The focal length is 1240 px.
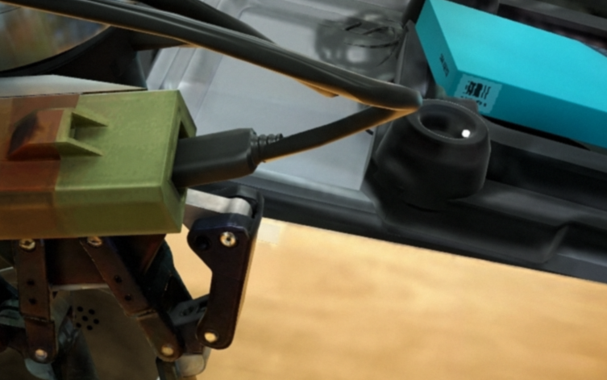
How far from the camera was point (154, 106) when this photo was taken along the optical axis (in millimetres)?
339

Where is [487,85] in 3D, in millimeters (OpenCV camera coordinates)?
(190, -107, 1278)

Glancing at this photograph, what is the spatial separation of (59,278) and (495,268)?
13.63 inches

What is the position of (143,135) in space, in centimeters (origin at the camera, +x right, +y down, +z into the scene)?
(-4.3, -1.4, 33.4)

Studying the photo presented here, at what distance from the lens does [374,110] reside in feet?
0.990

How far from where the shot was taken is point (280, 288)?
27.02 inches

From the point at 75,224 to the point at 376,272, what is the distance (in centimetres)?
39.3

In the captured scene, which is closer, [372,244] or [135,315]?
[135,315]

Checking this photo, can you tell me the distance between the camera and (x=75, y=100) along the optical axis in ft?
1.133

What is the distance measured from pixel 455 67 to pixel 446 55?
0.032 metres

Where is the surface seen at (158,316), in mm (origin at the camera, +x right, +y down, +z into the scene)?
(-54, 47, 462)

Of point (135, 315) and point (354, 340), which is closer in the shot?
point (135, 315)

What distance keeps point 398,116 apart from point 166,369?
0.221 metres

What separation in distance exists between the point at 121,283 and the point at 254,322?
21.7cm

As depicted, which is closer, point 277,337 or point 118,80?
point 118,80

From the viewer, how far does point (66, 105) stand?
0.345 meters

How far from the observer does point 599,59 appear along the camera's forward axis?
4.671ft

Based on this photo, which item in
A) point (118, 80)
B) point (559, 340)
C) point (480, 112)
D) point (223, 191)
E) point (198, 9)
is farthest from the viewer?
point (480, 112)

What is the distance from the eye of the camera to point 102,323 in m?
0.581

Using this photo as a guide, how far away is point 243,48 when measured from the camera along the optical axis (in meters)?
0.227

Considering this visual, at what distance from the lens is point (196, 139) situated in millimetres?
338

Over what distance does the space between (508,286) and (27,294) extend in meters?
0.350

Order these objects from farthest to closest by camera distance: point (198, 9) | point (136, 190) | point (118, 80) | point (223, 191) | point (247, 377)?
point (247, 377) → point (223, 191) → point (118, 80) → point (136, 190) → point (198, 9)
